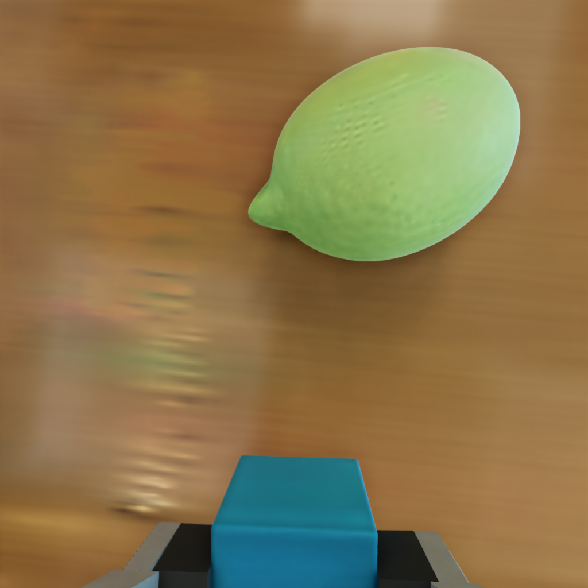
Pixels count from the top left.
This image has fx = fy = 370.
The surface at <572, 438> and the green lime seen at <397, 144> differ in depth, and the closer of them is the green lime seen at <397, 144>.
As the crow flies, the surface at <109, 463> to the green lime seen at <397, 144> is thirteen centimetres.
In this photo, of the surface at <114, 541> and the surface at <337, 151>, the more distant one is the surface at <114, 541>.
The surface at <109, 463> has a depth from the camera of twelve centimetres.
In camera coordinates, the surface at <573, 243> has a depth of eleven centimetres.
